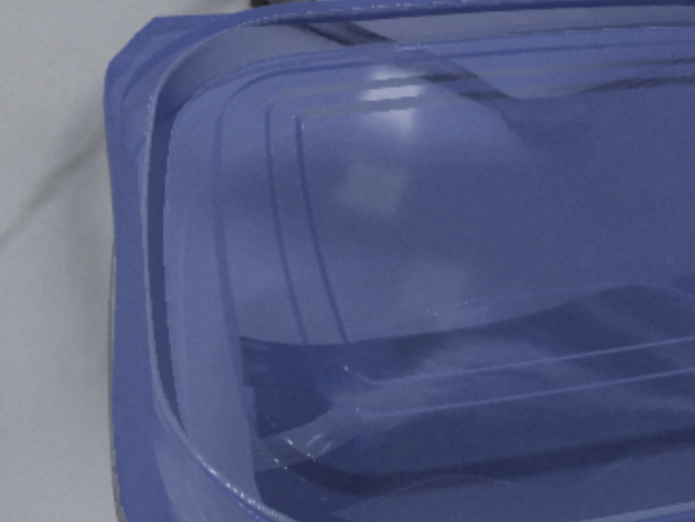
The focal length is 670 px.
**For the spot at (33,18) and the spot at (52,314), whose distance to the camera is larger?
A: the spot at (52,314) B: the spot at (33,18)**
B

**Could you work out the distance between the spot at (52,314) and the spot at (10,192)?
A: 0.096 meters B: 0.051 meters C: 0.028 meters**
B

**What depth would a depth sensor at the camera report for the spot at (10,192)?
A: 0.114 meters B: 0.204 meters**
B

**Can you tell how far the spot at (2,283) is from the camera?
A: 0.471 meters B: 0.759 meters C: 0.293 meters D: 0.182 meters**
D

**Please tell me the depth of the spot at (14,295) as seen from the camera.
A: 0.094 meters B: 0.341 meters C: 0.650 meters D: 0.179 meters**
D

